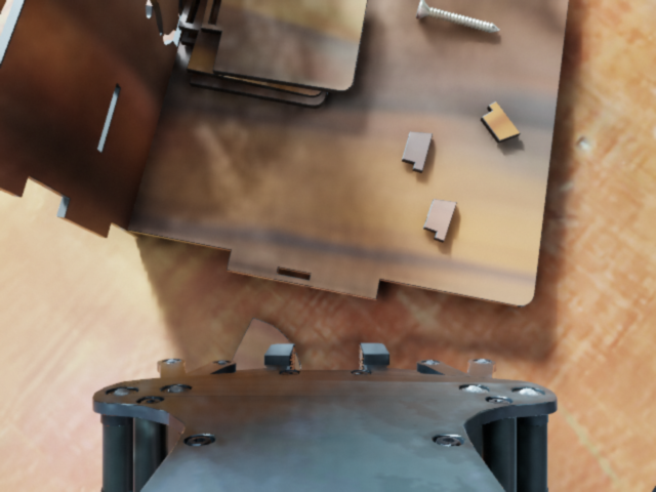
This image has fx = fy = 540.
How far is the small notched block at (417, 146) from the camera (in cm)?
22.9
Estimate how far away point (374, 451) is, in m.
0.07
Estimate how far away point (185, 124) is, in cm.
22.9
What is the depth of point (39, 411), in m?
0.22
